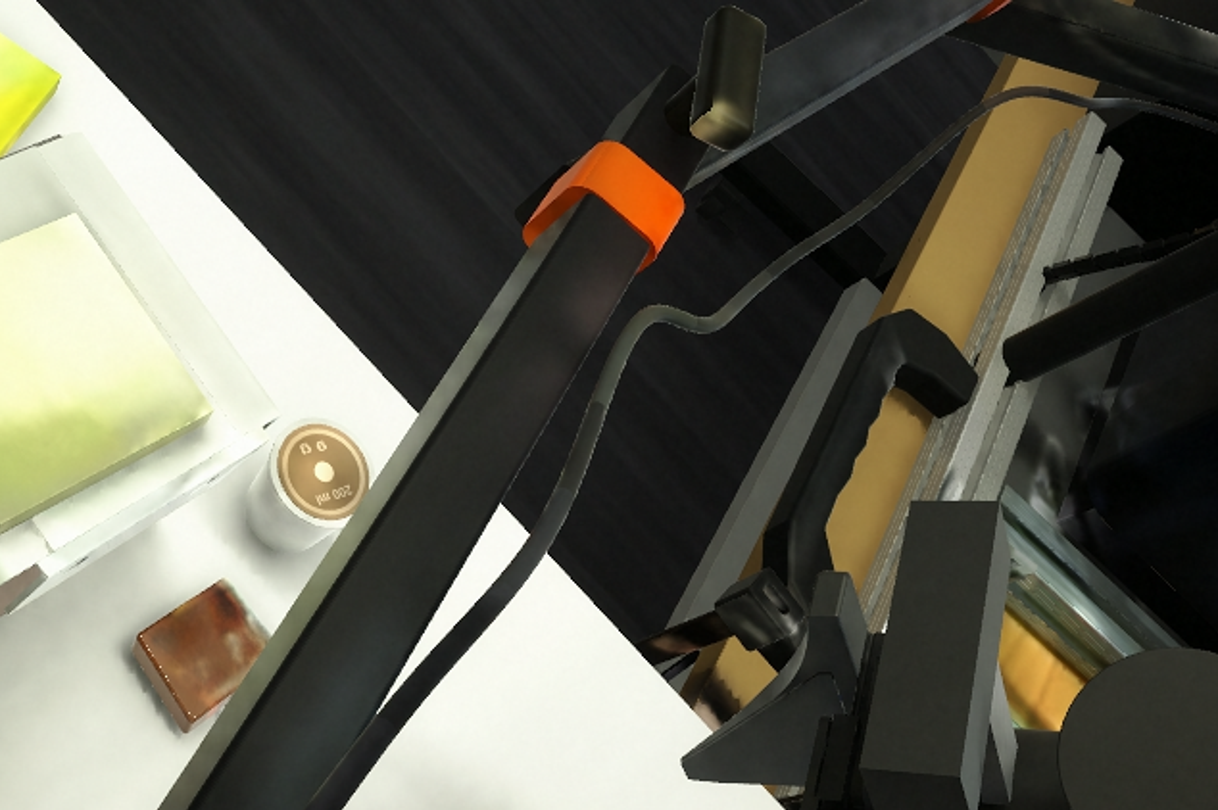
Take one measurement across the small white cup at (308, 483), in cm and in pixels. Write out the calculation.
Real size ≈ 6.0 cm
Edge pixels: (268, 544), (346, 428)
Size in the image = √((346 - 268)² + (544 - 428)²) = 140 px
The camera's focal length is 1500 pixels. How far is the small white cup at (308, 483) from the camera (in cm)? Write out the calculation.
Depth = focal length · real size / size in the image = 1500 · 6.0 / 140 = 64.3 cm
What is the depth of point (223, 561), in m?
0.623
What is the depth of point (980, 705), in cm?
39.3
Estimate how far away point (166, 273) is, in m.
0.499
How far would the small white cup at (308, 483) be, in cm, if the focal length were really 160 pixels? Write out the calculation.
Depth = focal length · real size / size in the image = 160 · 6.0 / 140 = 6.9 cm
